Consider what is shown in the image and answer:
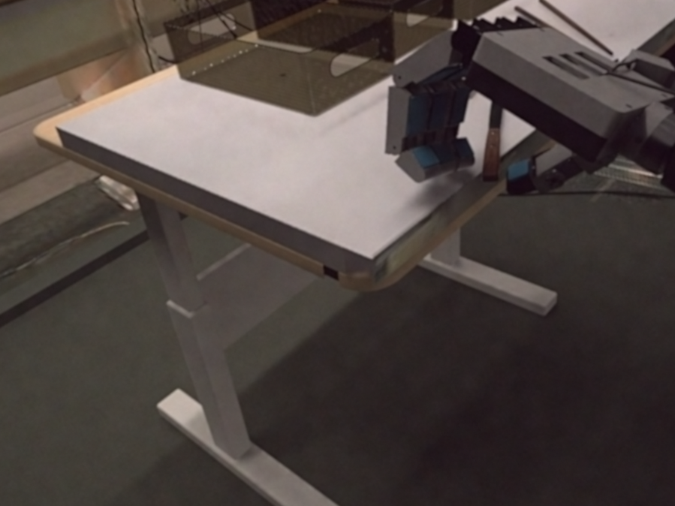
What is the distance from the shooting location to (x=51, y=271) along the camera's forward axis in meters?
1.678

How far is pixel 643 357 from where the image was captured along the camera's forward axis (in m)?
1.279

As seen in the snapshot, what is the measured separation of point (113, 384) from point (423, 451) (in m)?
0.668

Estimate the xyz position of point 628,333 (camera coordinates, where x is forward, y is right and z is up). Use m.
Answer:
(1.336, 0.591, -0.164)

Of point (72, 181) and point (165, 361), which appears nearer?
point (165, 361)

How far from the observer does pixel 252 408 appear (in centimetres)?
127.7

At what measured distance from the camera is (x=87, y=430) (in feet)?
4.177

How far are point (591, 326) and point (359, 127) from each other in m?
0.881

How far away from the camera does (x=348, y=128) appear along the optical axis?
701 millimetres

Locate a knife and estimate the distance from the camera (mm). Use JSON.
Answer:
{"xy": [491, 167], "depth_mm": 582}

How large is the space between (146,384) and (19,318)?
45.7cm

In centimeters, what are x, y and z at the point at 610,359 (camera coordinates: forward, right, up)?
(128.5, 53.4, -20.8)

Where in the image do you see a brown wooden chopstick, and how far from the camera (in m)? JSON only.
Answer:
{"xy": [590, 37], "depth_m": 0.828}

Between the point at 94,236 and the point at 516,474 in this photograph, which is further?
the point at 94,236

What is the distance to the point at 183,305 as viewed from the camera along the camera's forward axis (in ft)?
3.115

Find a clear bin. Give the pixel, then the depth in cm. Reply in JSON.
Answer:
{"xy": [336, 61], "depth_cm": 85.9}

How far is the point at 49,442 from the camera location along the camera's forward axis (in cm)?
125.8

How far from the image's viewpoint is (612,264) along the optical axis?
1519 mm

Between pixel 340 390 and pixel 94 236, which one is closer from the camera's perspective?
pixel 340 390

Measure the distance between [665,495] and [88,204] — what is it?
170.9 centimetres
